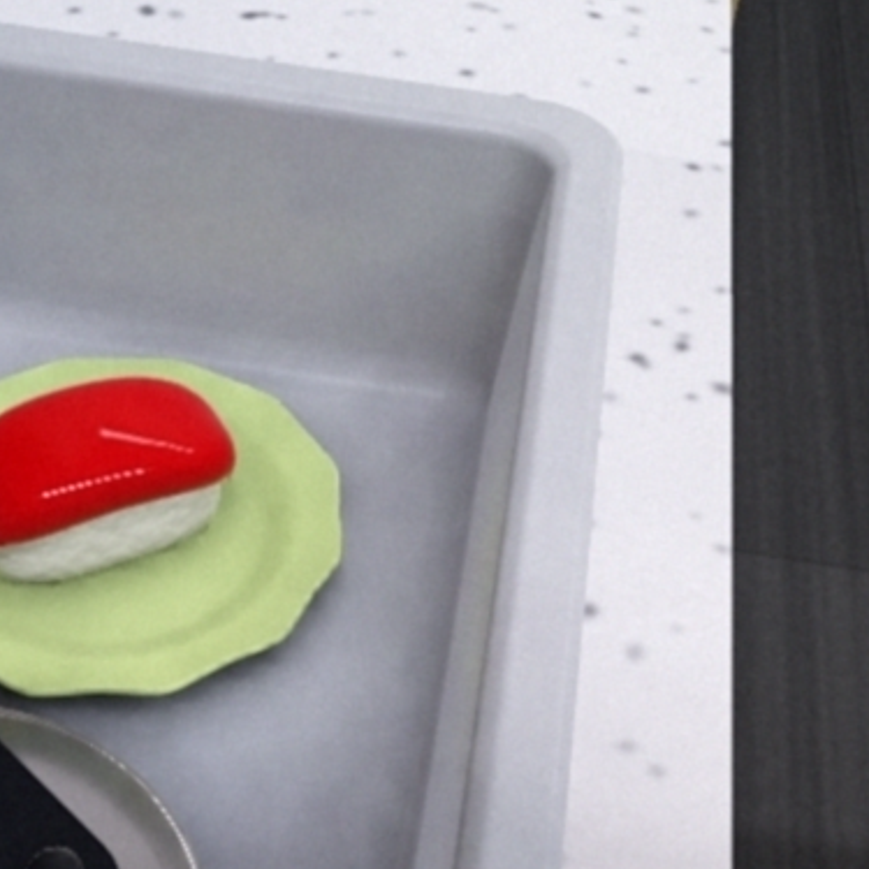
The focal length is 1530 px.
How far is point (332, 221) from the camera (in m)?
0.33
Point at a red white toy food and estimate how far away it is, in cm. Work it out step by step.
Position in the image: (66, 506)
Edges: (65, 387), (123, 560)
Size in pixels = √((123 - 65)² + (560 - 387)²) = 182 px
Physical size ≈ 3.6 cm
Depth = focal length × physical size / size in pixels = 1530 × 3.6 / 182 = 30.3 cm
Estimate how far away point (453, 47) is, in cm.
34.1
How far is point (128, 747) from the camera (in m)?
0.28
